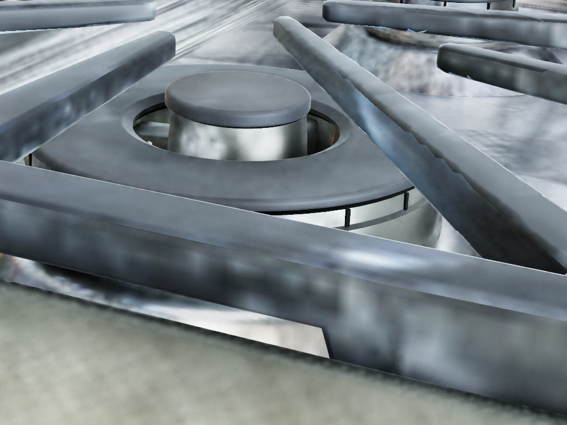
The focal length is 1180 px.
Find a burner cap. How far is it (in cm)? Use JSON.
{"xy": [209, 96], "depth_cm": 31.2}
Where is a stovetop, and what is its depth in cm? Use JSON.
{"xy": [427, 333], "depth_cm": 15.5}
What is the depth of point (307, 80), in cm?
36.2
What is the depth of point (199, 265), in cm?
16.6
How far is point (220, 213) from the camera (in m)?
0.173
